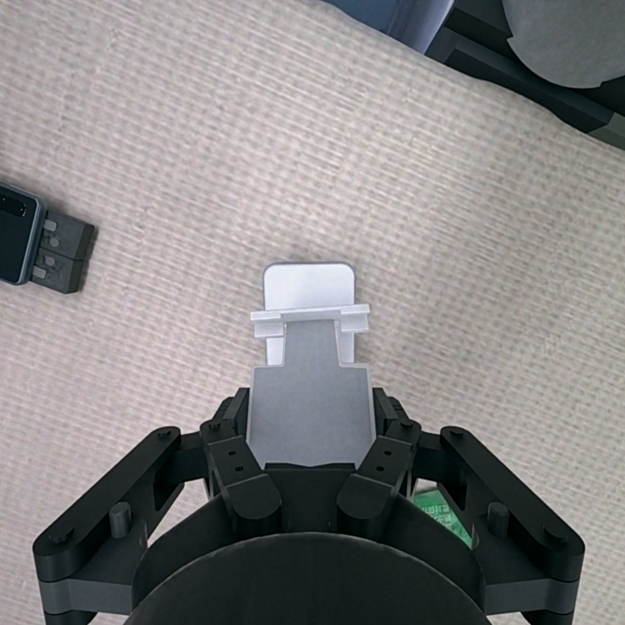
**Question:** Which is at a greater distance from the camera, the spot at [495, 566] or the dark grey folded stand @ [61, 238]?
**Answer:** the dark grey folded stand @ [61, 238]

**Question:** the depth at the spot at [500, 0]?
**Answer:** ~23.5 centimeters

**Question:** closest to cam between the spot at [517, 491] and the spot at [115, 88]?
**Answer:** the spot at [517, 491]

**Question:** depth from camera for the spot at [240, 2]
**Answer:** ~25.0 centimeters

